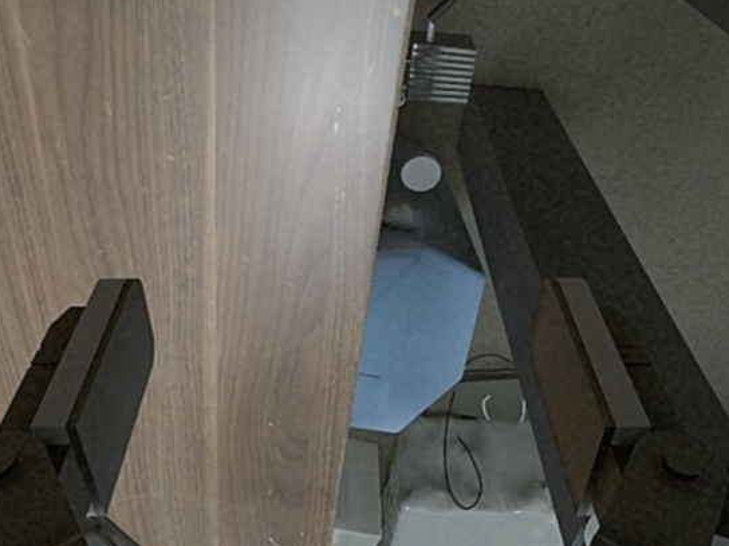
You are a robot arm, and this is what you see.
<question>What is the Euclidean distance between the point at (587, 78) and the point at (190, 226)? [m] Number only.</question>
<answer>1.06</answer>
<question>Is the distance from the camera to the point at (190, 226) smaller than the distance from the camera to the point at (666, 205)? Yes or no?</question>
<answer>Yes.</answer>
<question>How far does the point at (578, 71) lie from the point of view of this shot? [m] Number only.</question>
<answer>1.31</answer>
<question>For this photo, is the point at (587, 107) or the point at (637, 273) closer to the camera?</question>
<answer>point at (637, 273)</answer>
